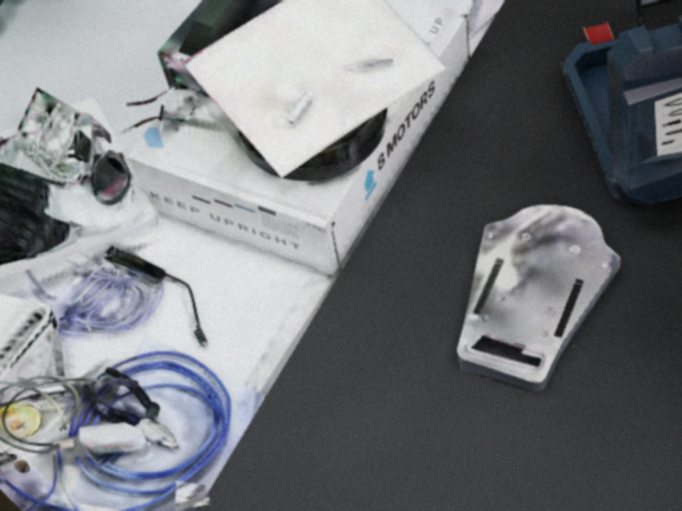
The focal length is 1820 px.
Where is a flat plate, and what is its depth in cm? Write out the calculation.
Position in the image: (535, 277)
Edge pixels: (473, 276), (590, 310)
Apparent size = √((590 − 473)² + (310 − 276)²) = 122 px
Actual size ≈ 16.1 cm
Distance = focal length × actual size / apparent size = 1820 × 16.1 / 122 = 240.2 cm
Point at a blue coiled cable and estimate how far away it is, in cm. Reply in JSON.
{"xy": [187, 473], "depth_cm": 235.8}
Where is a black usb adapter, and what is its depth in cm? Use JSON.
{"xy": [139, 263], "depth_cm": 256.7}
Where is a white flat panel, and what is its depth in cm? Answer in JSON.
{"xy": [355, 65], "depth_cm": 249.4}
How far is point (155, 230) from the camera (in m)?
2.62
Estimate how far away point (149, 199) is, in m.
2.62
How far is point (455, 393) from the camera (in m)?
2.35
